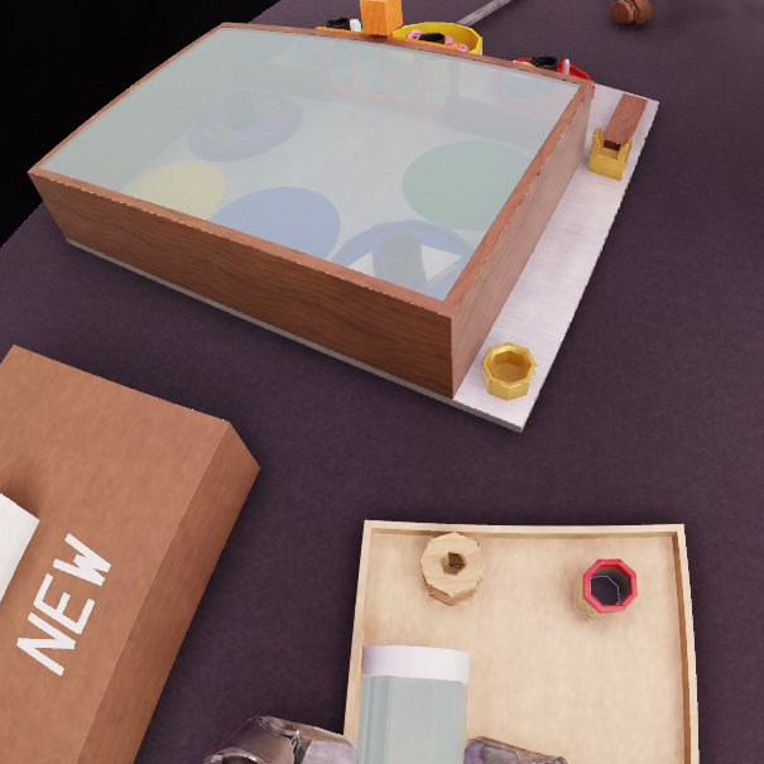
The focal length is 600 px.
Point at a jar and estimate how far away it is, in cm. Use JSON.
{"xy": [404, 710], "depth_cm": 13.9}
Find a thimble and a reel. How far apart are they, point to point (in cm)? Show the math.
Thimble: pixel (601, 597), depth ≈ 20.0 cm
Reel: pixel (466, 584), depth ≈ 19.0 cm
Difference in the image plane ≈ 5.1 cm
Depth difference = 20.0 - 19.0 = 1.0 cm
Straight-line distance = √(difference in the image plane² + depth difference²) = √(5.1² + 1.0²) = 5.2 cm
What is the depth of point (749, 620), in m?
0.198
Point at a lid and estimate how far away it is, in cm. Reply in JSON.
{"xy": [11, 677], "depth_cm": 15.3}
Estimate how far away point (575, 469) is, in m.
0.241
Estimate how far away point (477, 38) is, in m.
0.411
